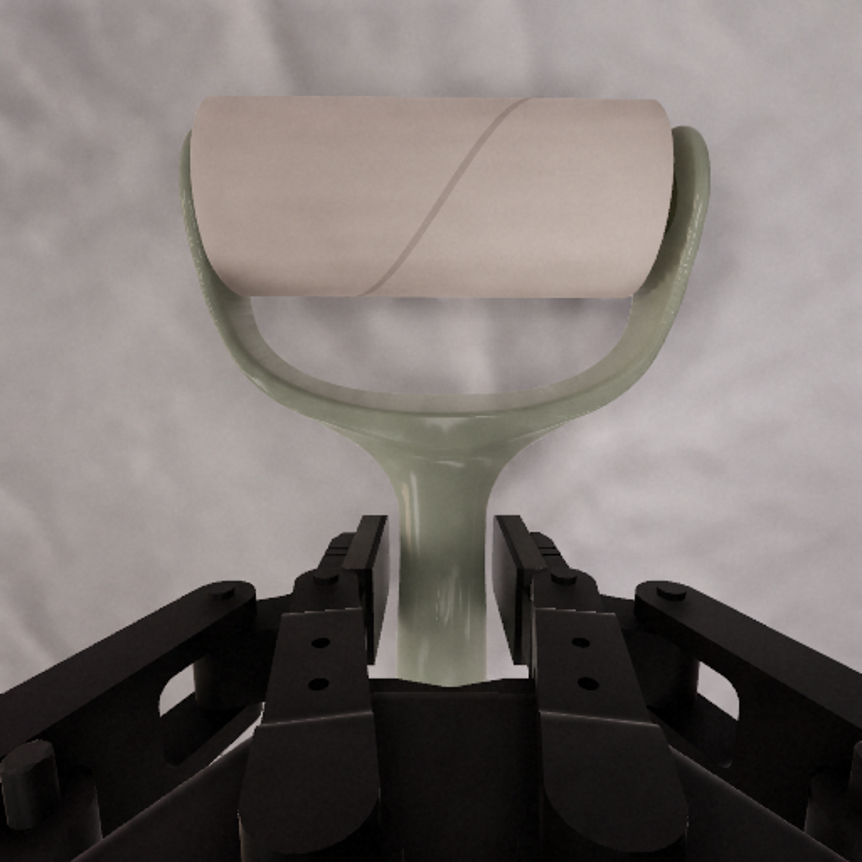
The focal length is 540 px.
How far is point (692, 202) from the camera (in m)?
0.12
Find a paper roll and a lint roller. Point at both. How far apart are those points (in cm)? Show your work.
Paper roll: at (389, 164), depth ≈ 11.1 cm
Lint roller: at (440, 608), depth ≈ 12.6 cm
Offset in the image plane ≈ 9.6 cm
Depth offset = 12.6 − 11.1 = 1.5 cm
Distance = √(offset in the image plane² + depth offset²) = √(9.6² + 1.5²) = 9.7 cm
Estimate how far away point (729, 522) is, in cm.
17.6
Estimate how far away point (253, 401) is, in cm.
16.9
